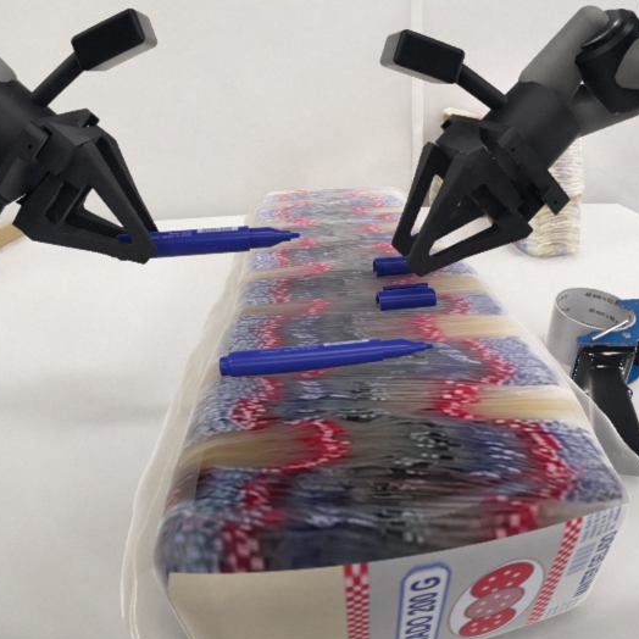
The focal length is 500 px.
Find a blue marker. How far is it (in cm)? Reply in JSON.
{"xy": [228, 364], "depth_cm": 26.7}
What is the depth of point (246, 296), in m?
0.39
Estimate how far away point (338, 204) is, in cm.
63.6
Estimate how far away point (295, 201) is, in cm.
66.0
